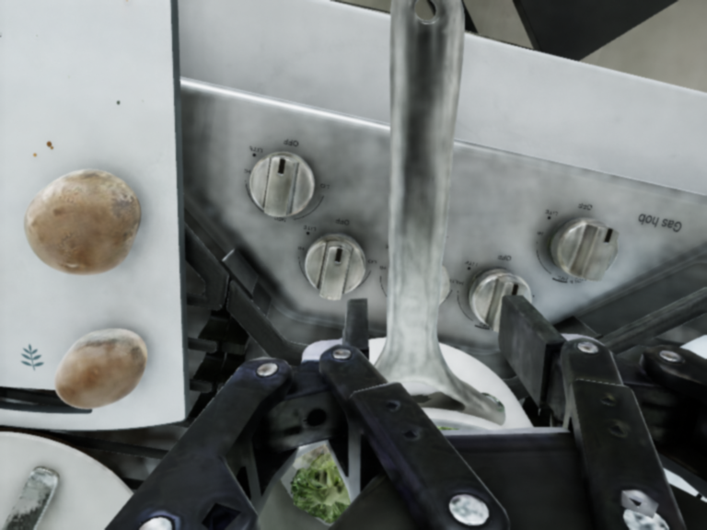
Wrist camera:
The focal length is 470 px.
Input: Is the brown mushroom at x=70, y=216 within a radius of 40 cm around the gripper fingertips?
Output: Yep
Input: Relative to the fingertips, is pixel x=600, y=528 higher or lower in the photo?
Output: Lower
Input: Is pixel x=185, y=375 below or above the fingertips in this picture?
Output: Below
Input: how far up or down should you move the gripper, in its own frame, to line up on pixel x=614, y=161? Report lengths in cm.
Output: up: 3.2
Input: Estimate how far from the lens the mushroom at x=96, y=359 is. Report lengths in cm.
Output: 28.4
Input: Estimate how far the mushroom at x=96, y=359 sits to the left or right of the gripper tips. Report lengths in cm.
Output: left: 18.4
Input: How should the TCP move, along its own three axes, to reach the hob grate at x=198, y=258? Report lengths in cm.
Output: left: 13.1, down: 2.6, forward: 14.5
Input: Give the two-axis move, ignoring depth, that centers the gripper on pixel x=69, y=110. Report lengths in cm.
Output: left: 19.3, up: 6.9
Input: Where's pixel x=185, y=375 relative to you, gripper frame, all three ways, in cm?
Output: left: 14.8, down: 11.3, forward: 13.7
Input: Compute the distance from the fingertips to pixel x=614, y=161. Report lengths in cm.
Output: 25.4
